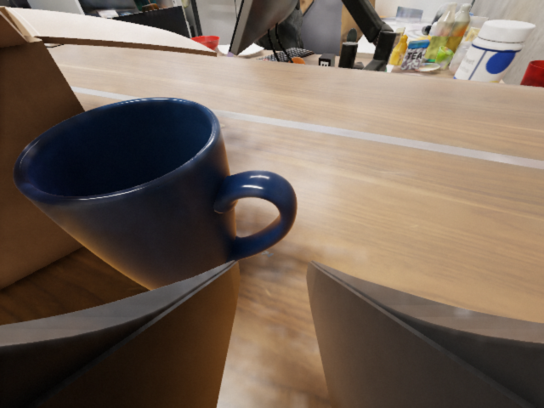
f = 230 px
Laterally, the dark blue cup seen at x=161, y=161 lies away from the gripper tips by 0.08 metres left.
Relative to the jaws, the side-to-side position of point x=410, y=282 is 0.10 metres right.
For alignment with point x=225, y=143, the direction of travel is left.
The axial distance from the jaws to the dark blue cup seen at x=161, y=161 is 0.08 metres.
